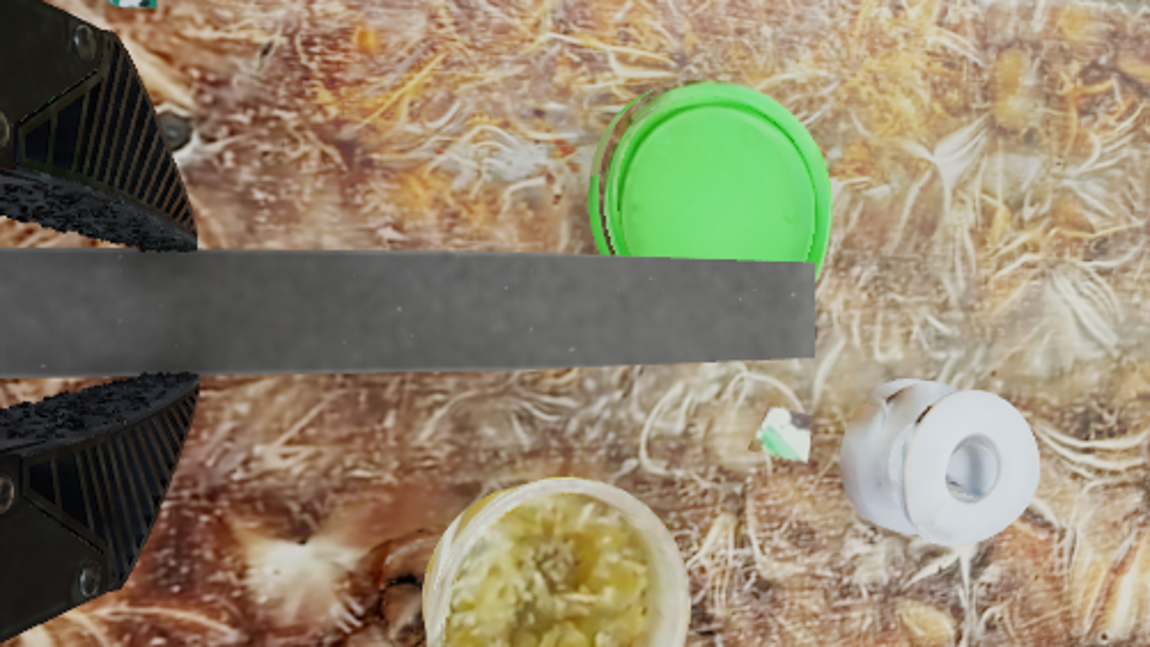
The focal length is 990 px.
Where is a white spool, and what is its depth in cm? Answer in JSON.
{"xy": [942, 473], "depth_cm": 30.1}
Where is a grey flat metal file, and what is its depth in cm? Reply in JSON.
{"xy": [726, 306], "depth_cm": 21.7}
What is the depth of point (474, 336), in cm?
20.6
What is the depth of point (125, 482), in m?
0.158
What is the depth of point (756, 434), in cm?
31.0
